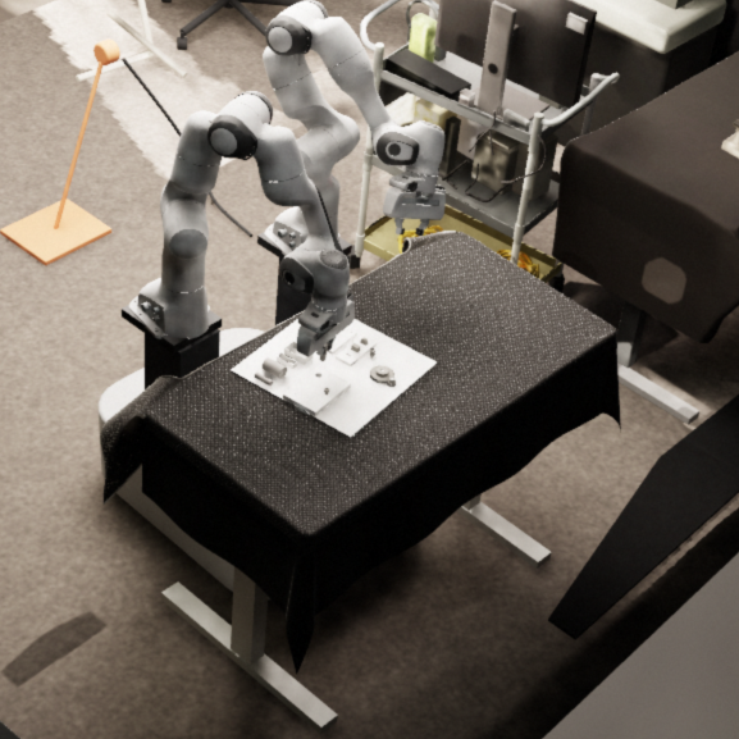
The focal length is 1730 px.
Prompt: What is the depth value of the black angular panel at pixel (646, 534) in meters? Reply in plain English.
Response: 5.22 m, roughly.

Prompt: How far off is the black rectangular slab at pixel (437, 83) from whoever took this picture in meters? Reply in plain English.
Response: Somewhere near 5.49 m.

Prompt: Please verify whether the lens is less than 3.7 m from the desk at pixel (693, 227). True or false?
Response: False

Prompt: Camera distance of the surface at (548, 588) in meters? Reply in plain English.
Response: Around 5.04 m.

Prompt: Compute the depth of the surface at (422, 319) in camera coordinates. (Unit: meters) Reply in plain English.
Response: The surface at (422, 319) sits about 4.67 m away.

